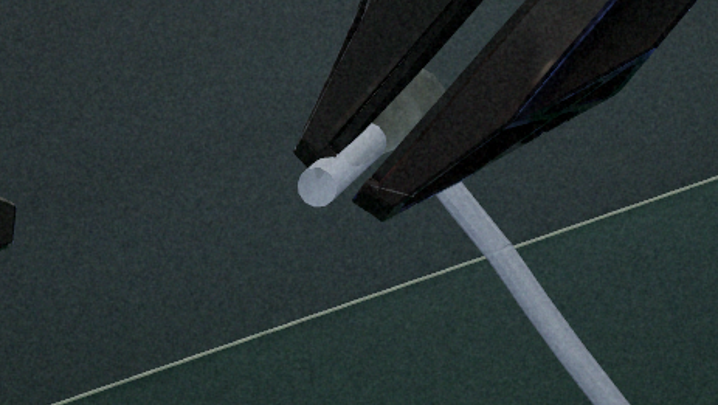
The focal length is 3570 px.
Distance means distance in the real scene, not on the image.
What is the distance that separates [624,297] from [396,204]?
1.063 ft

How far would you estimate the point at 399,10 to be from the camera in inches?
17.62

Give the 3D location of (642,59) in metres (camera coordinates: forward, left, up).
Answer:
(0.461, -0.037, 0.018)

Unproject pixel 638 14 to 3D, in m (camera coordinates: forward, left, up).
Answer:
(0.460, -0.036, 0.024)

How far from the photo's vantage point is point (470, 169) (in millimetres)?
463

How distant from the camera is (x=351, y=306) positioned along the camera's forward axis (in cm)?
77.3

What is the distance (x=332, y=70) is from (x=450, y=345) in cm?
28.5

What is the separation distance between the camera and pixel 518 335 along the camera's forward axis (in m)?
0.746

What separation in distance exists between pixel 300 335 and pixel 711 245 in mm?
102

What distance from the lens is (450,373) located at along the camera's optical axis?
0.725 m

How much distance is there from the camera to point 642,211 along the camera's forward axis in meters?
0.828

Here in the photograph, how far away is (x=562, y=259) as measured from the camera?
796 millimetres

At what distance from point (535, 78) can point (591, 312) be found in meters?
0.313

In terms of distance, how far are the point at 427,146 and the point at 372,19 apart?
17mm

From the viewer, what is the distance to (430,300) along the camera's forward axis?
0.773 metres

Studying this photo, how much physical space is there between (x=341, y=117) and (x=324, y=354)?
29.8 centimetres

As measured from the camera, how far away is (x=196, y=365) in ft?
2.431

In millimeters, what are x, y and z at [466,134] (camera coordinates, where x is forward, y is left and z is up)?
(448, -13, 9)
